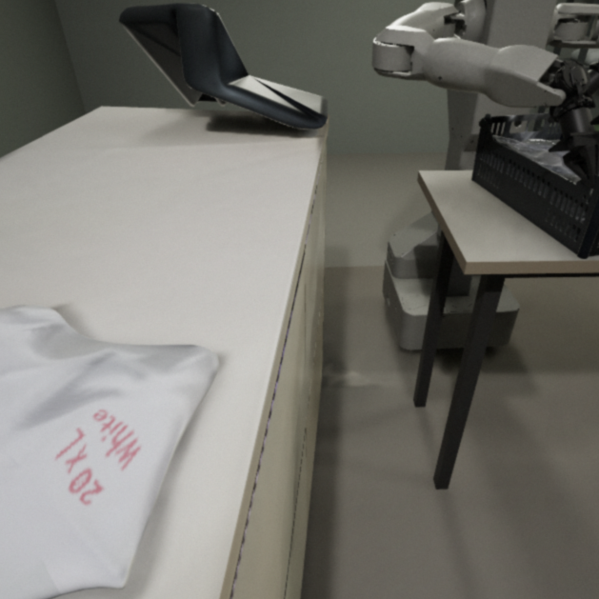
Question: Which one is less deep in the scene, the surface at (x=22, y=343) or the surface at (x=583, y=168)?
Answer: the surface at (x=22, y=343)

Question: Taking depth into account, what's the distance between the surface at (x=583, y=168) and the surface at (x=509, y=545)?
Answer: 1.09 meters

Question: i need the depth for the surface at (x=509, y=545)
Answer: 1.37 meters

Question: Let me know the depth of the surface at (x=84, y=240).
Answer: 0.74 meters

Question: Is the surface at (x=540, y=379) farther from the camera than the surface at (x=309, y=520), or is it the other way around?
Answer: the surface at (x=540, y=379)

